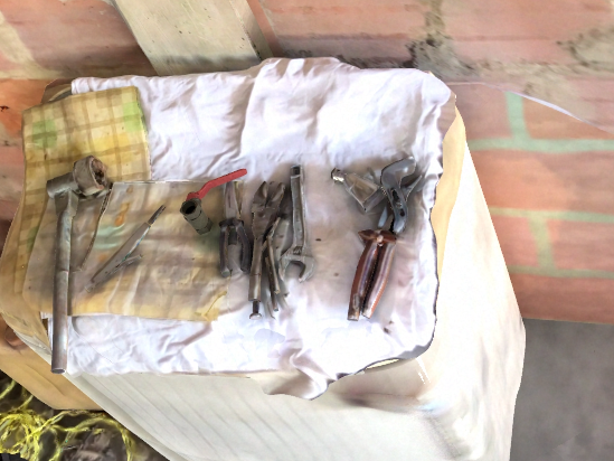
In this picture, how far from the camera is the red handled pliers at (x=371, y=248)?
1.46 m
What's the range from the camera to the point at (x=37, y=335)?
1.64 m
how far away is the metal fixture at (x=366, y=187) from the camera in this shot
1.51 m
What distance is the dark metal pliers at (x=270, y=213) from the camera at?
1.56 m
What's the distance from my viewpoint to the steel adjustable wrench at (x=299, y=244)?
1.52 m
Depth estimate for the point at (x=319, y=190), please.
1.57 m
